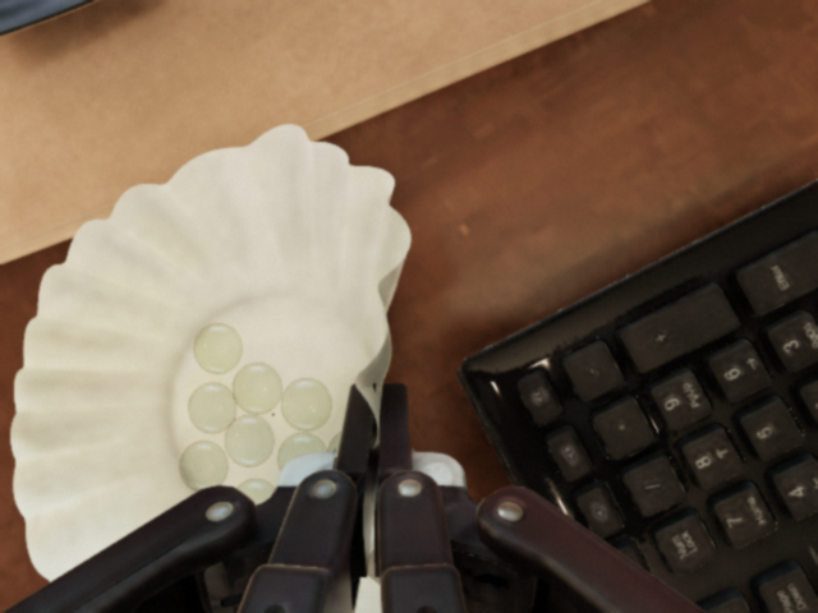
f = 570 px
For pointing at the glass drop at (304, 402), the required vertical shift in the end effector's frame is down.
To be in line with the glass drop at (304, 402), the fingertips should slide 2.7 cm left.
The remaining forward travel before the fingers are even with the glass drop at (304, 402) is 3.1 cm.
